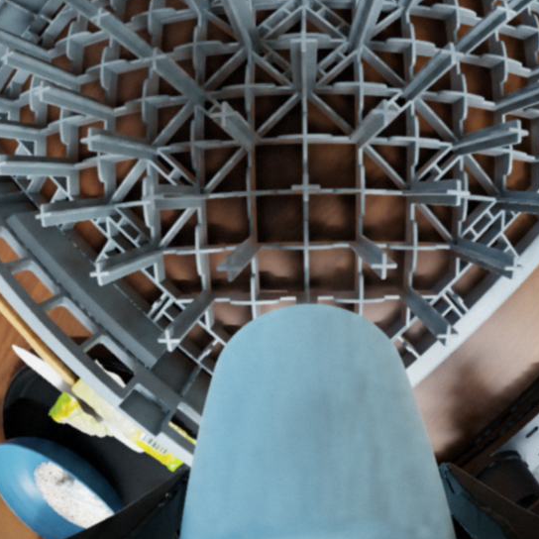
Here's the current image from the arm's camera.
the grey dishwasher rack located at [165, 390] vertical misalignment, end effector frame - 42 millimetres down
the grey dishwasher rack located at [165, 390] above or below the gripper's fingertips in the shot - above
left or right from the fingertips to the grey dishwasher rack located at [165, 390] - left
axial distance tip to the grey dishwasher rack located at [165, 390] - 125 millimetres
